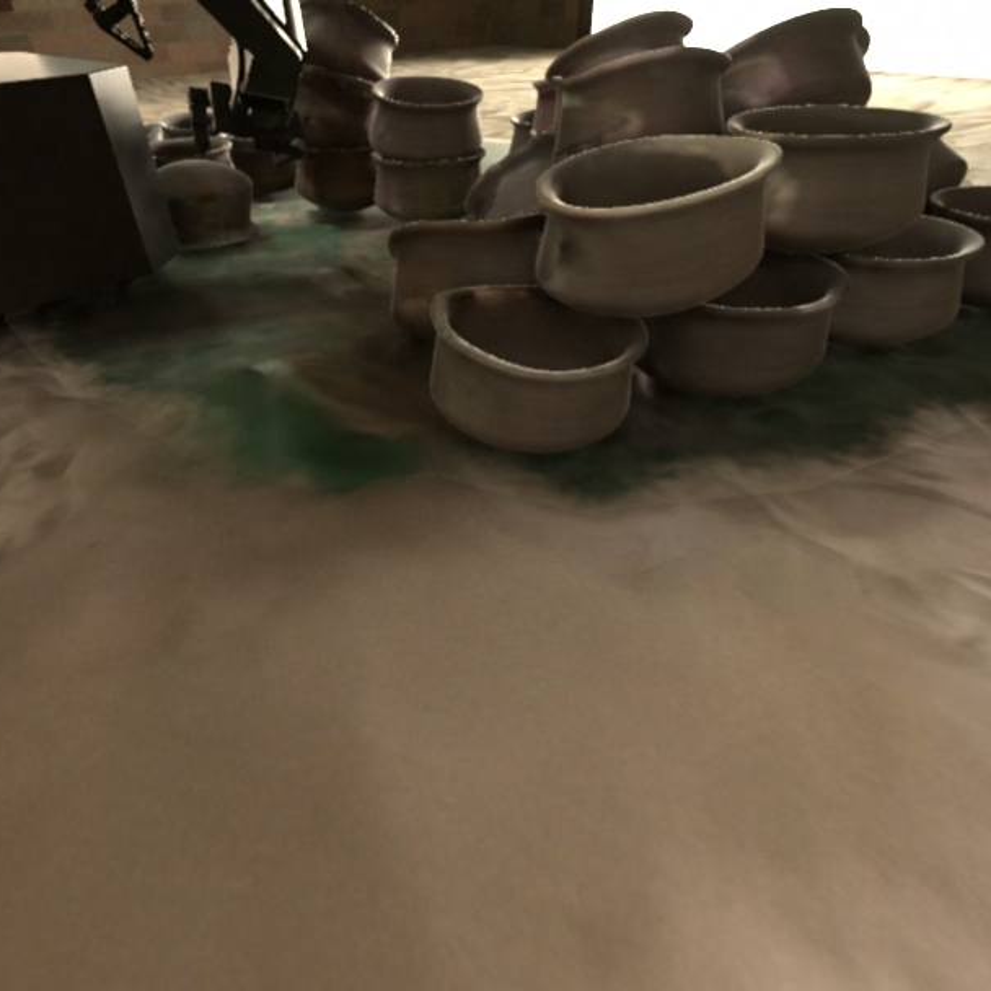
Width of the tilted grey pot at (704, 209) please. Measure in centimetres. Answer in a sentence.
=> The true width of the tilted grey pot at (704, 209) is 16.4cm.
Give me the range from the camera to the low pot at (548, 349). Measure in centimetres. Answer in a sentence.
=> The distance between the lens and the low pot at (548, 349) is 65.8cm.
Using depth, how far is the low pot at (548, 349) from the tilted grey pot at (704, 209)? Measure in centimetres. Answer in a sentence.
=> The low pot at (548, 349) and the tilted grey pot at (704, 209) sit about 21.8cm from each other.
